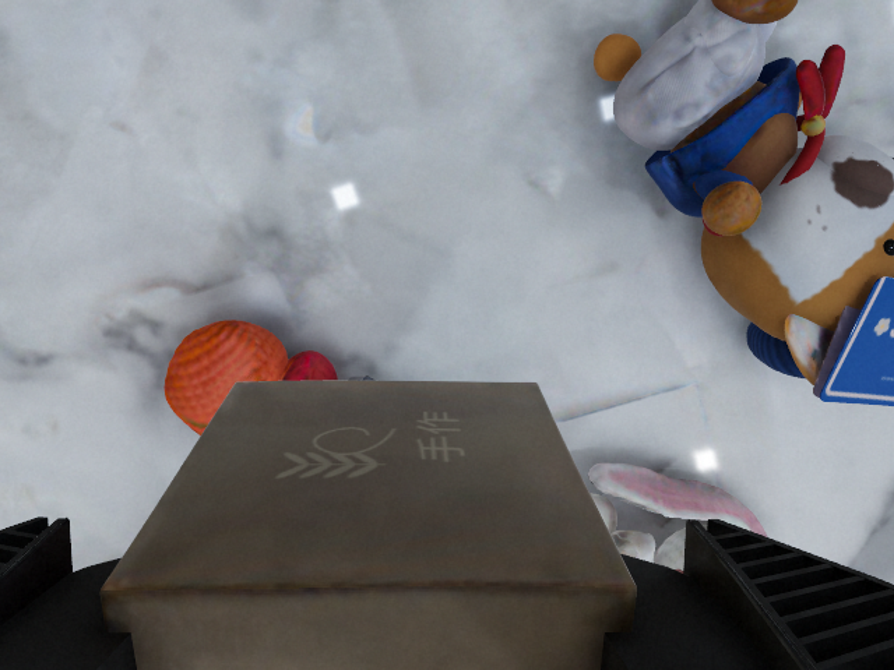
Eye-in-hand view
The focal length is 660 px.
Tool tip moves 3.3 inches along its heading. Still short of the plush toy at (687, 496) afterwards? Return a boolean.
true
Can you see if the brown plush toy at (836, 296) is left of the fingertips? Return a boolean.
false
Checking: how far is the brown plush toy at (836, 296) from my camera right now in inches? Roughly is fine. Reply in plain English.
It's about 7 inches away.
left/right distance from the fingertips to the plush toy at (687, 496)
(Unit: inches) Roughly is fine. Reply in plain English.
Looks like 4 inches right.
To point directly at the brown plush toy at (836, 296), which way does the arm need to shift in the wrist camera view, upward or downward? Reply in plain English.
Up from the camera's view.
